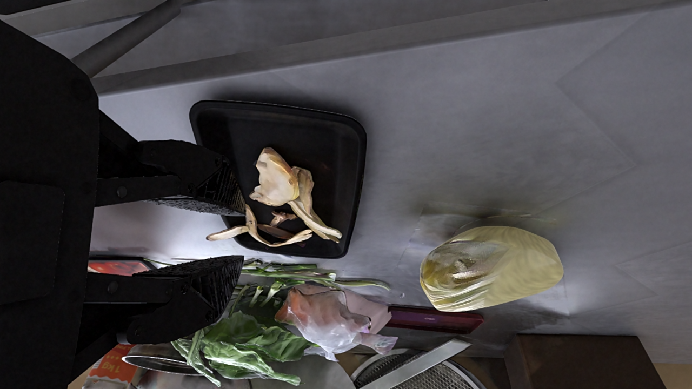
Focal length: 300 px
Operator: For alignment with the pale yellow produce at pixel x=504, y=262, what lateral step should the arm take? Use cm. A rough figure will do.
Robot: About 22 centimetres right.
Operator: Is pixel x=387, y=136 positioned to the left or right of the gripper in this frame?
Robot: Should be right.
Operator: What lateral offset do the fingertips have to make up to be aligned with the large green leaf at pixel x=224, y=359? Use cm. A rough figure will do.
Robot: Just about 16 centimetres left.
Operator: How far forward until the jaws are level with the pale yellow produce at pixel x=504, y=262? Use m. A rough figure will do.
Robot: 0.14 metres or so.
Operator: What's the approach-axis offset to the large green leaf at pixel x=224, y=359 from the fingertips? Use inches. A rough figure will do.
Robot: I'd say 12 inches.
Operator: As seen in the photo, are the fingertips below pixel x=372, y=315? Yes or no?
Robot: No.
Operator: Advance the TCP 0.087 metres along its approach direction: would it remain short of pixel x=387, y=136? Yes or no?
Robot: No
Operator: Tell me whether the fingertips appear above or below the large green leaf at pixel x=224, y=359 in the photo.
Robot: The fingertips appear above the large green leaf at pixel x=224, y=359 in the photo.
